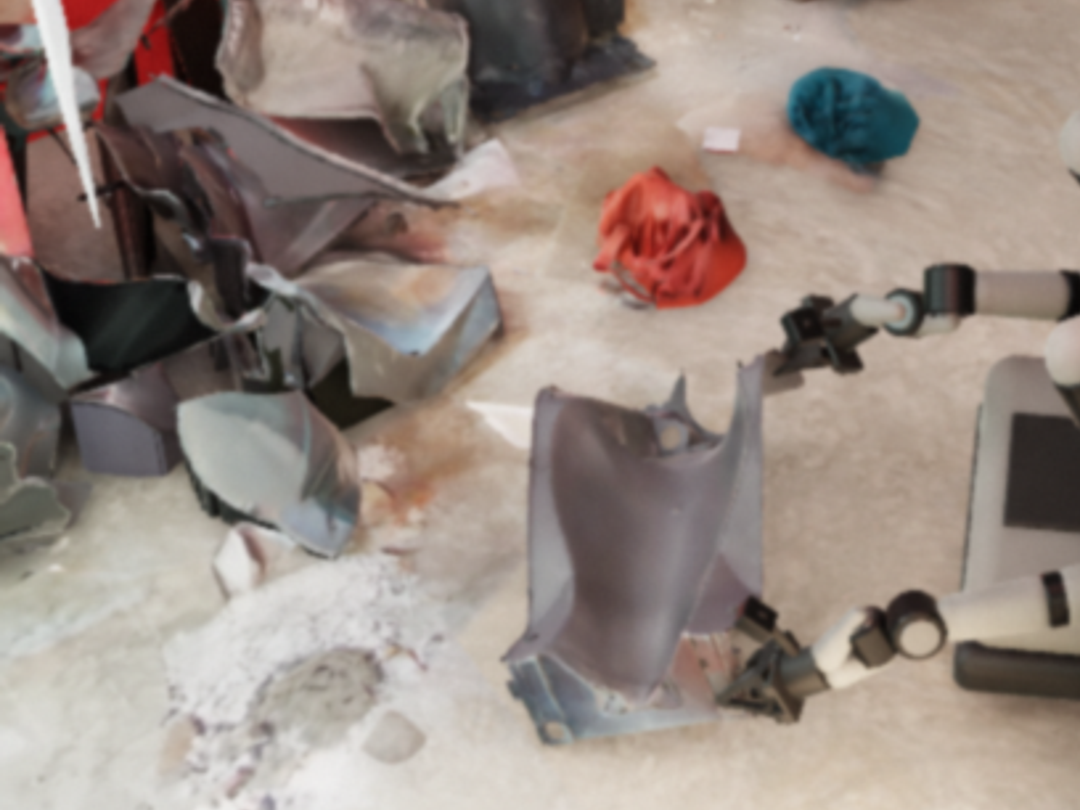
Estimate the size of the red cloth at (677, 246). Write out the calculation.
Real size ≈ 21.3 cm
Opposite edges: (602, 209), (737, 276)
Size in the image = √((737 − 602)² + (276 − 209)²) = 151 px
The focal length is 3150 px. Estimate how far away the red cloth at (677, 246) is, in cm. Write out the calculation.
Distance from the camera = focal length × real size / size in the image = 3150 × 21.3 / 151 = 444.3 cm
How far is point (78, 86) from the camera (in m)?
4.071
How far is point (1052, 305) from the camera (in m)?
3.840
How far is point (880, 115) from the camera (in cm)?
457.1
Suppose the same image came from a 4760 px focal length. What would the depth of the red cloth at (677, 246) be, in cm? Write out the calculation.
Distance from the camera = focal length × real size / size in the image = 4760 × 21.3 / 151 = 671.4 cm
